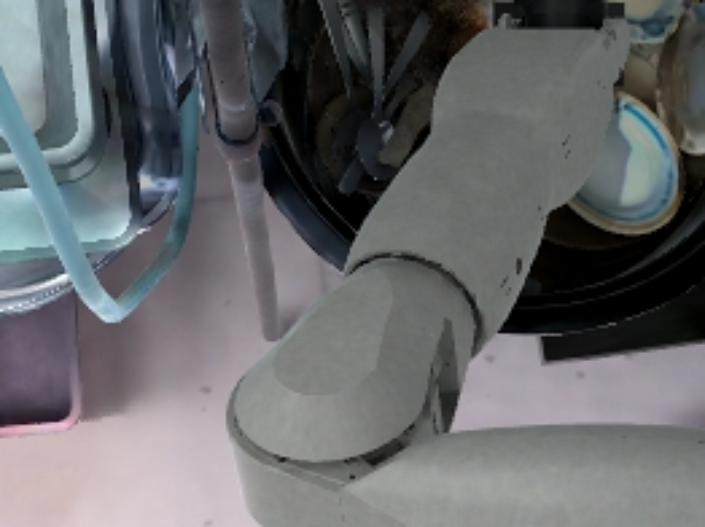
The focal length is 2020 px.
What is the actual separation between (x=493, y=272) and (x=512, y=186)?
70 millimetres

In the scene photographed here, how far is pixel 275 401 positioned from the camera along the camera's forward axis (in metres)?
1.091

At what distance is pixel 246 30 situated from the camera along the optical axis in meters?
1.503

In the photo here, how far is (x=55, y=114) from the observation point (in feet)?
4.500

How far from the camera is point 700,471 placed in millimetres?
1003

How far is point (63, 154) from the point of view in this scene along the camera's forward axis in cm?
133.0

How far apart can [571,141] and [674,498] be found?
0.390 metres

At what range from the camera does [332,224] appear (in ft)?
5.619

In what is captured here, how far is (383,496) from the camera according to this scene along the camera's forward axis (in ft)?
3.451

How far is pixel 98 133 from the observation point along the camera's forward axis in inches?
53.87

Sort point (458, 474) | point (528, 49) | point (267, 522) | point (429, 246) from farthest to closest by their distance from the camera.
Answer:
point (528, 49), point (429, 246), point (267, 522), point (458, 474)

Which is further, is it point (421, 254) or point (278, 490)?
point (421, 254)

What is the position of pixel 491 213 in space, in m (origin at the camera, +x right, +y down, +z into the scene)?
(0.084, -0.030, 1.223)

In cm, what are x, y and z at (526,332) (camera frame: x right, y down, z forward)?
(14.5, 5.7, 168.8)

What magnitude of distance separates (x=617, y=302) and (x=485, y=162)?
0.472 metres

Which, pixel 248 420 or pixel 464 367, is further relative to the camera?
pixel 464 367

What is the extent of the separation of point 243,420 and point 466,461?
133 mm
